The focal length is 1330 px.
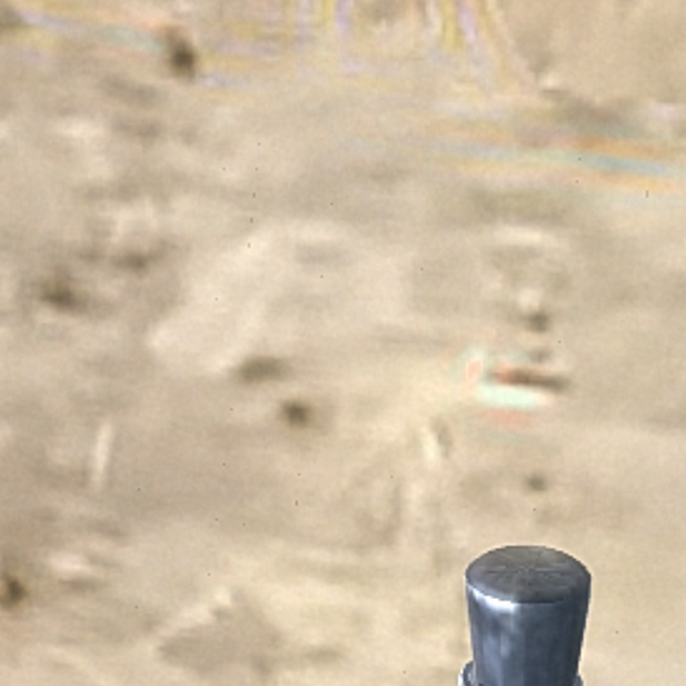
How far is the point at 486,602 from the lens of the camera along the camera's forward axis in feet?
0.320

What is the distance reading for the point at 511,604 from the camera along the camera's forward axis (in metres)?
0.096

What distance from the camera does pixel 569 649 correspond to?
0.323ft

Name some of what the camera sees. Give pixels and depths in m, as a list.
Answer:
- metal bolt [514,634]: 0.097 m

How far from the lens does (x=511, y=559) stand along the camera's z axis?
0.102m

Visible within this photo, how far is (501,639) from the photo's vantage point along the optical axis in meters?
0.098

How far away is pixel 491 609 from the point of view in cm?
9.7
